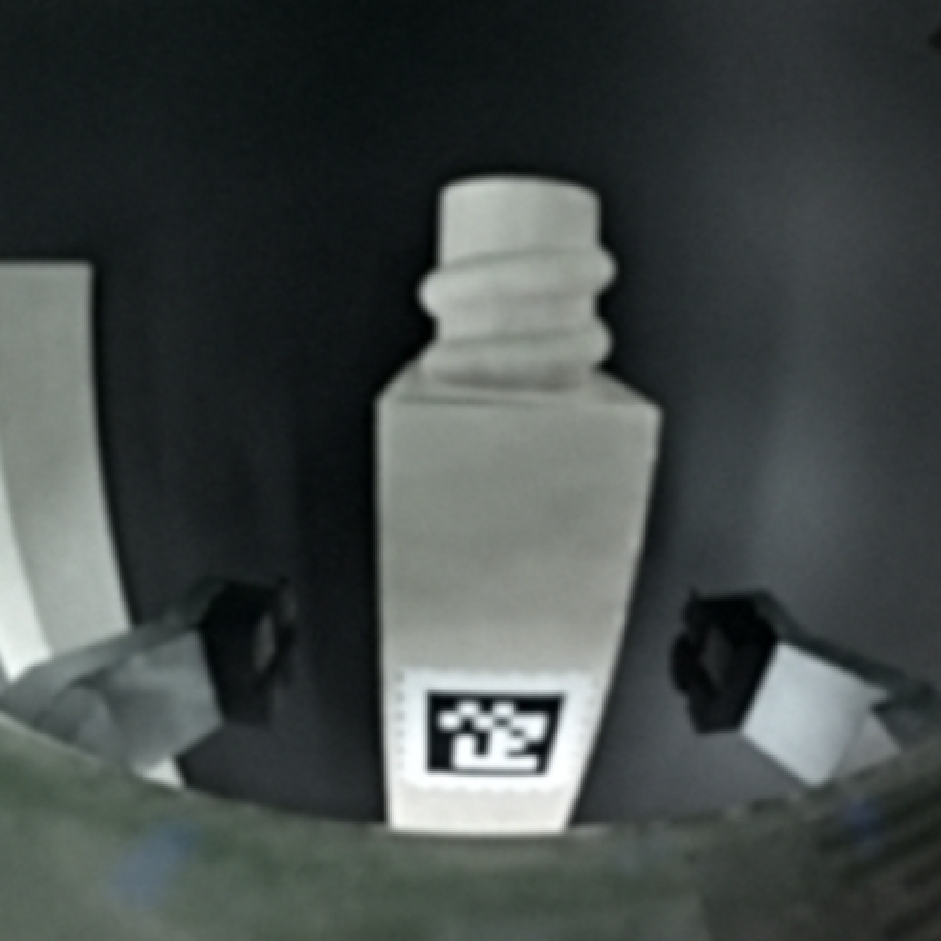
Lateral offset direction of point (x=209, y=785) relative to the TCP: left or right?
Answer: Left for point (x=209, y=785).
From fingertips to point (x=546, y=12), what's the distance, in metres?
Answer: I estimate 0.107m.
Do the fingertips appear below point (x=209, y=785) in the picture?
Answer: No.
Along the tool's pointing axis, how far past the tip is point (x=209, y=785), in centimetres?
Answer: 1.8cm from the fingertips.
